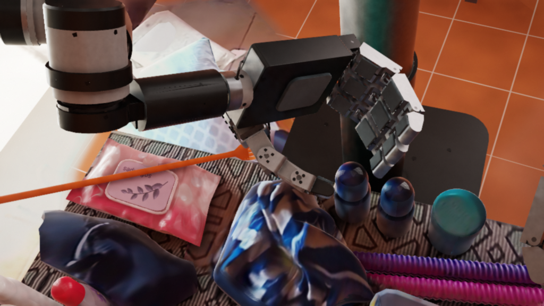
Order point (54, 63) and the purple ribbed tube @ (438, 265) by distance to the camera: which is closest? point (54, 63)
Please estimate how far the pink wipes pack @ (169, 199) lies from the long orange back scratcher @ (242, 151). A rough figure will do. 5 in
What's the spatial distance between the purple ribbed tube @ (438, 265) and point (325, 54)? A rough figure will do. 11 in
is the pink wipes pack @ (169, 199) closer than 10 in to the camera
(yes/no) no
